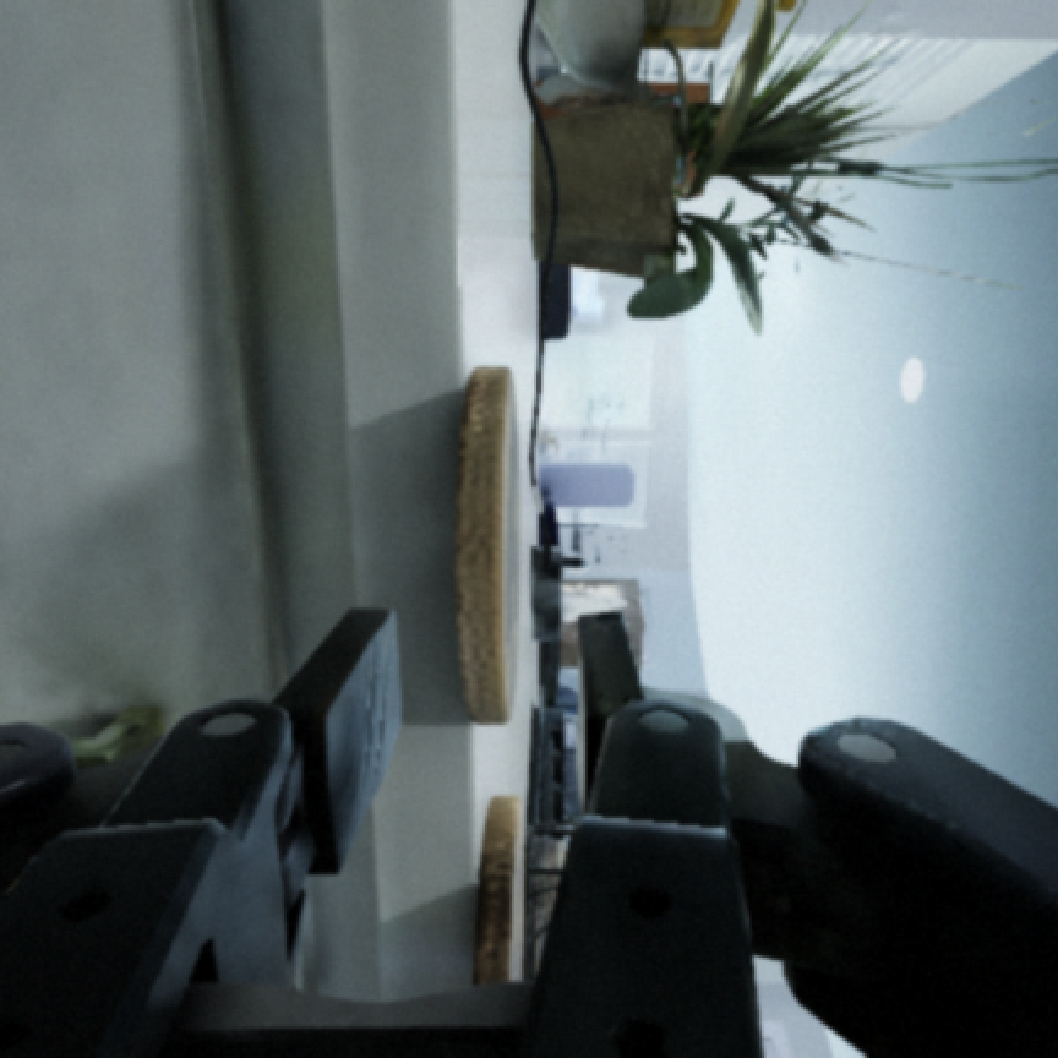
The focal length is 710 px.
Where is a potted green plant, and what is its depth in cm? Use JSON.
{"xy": [640, 162], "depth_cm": 70.4}
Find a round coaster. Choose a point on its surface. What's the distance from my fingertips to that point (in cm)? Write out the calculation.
Where the fingertips would meet: pixel (491, 663), depth ≈ 11.9 cm
Round coaster: pixel (498, 535), depth ≈ 15.7 cm
Ahead = object depth - fingertip depth = 15.7 - 11.9 = 3.8 cm
Right of the fingertips ≈ -0.2 cm
Down from the fingertips ≈ -2.1 cm
Distance = √(ahead² + right² + down²) = √(3.8² + (-0.2)² + (-2.1)²) = 4.3 cm
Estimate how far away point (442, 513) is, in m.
0.183
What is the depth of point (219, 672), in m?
0.213
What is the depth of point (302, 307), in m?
0.207
